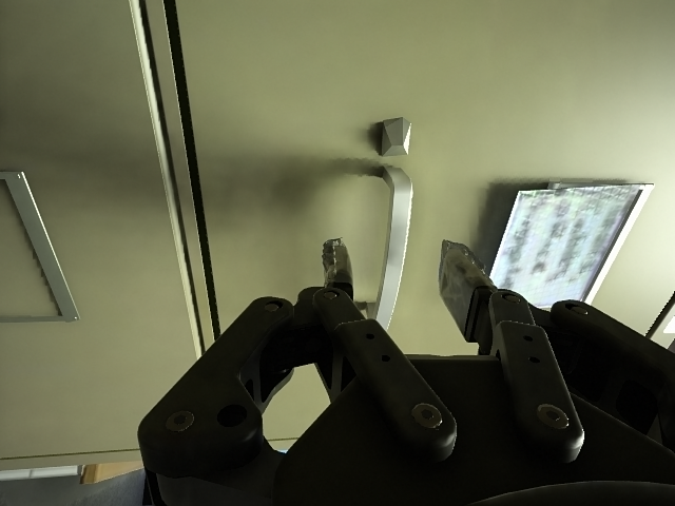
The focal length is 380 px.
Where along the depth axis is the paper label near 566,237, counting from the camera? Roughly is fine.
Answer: ~22 cm
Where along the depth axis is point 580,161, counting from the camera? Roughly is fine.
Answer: ~20 cm
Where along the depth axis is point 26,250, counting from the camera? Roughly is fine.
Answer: ~19 cm
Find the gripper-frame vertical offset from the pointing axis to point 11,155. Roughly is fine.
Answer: up 5 cm
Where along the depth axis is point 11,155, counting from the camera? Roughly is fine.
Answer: ~16 cm
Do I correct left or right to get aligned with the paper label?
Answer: right
